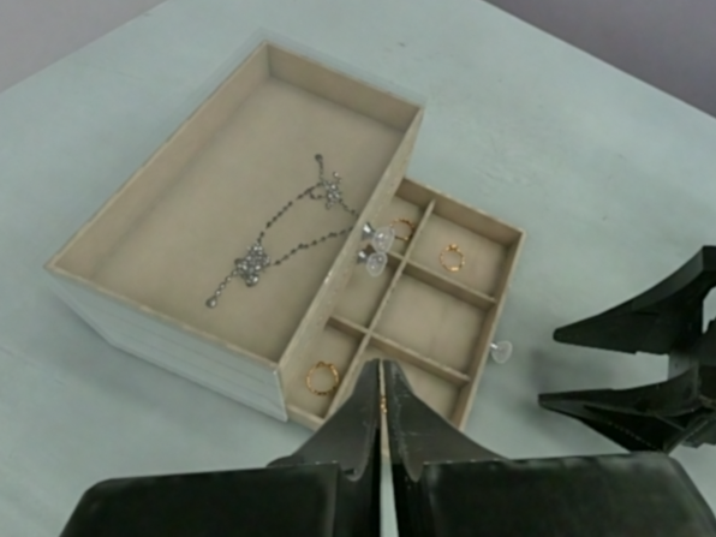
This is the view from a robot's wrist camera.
Measured against the claw, the beige jewelry box located at (x=270, y=206) lies left.
Straight-line range from the fingertips to the beige container located at (x=381, y=238): 5 inches.
From the look of it, the beige jewelry box located at (x=270, y=206) is 9 inches from the camera.
The range from the camera to point (x=321, y=373) is 12 inches.
Projected onto the approach axis, the distance from the fingertips to point (x=536, y=156) comes to 13 inches.
